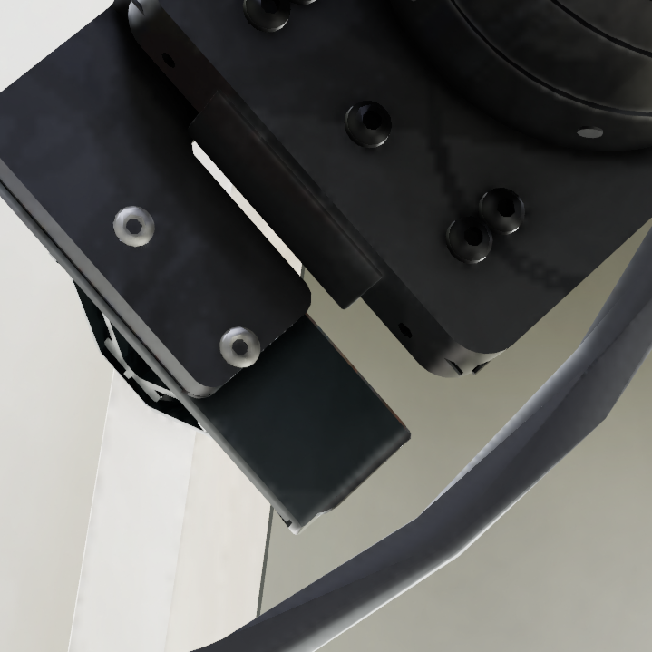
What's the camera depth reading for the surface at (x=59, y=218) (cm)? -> 36.2 centimeters.
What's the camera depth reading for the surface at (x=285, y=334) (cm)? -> 37.4 centimeters.
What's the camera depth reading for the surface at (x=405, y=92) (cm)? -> 35.8 centimeters.
